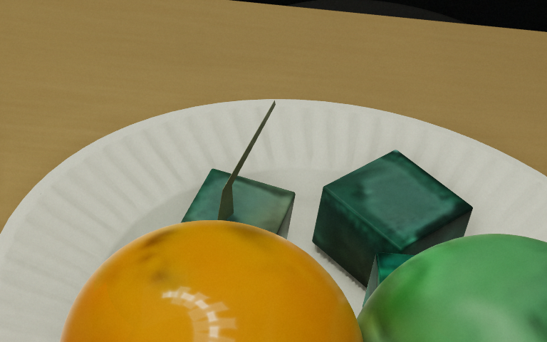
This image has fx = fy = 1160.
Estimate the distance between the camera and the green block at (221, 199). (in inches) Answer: roughly 14.3 inches
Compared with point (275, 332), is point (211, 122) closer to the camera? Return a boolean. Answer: false
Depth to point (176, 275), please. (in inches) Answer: roughly 10.8 inches
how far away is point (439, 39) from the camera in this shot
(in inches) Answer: roughly 21.3 inches
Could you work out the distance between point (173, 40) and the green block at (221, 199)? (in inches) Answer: roughly 6.4 inches
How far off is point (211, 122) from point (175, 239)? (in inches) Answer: roughly 5.9 inches
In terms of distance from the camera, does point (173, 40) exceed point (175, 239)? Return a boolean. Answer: true
